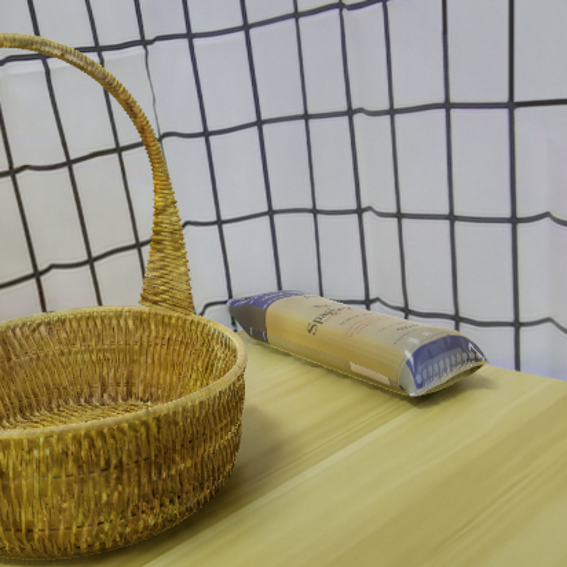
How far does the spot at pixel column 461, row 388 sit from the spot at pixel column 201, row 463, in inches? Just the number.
10.1
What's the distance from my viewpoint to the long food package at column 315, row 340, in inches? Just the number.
27.3
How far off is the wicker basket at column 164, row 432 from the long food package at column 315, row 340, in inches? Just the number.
11.1
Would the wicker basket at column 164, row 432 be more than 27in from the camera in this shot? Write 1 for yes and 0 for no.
0
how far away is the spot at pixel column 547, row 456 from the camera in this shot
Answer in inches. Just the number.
20.3
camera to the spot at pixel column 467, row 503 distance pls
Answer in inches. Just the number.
18.4
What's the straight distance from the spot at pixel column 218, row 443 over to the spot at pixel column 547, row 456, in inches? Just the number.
8.4
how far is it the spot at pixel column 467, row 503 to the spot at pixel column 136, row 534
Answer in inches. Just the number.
7.6
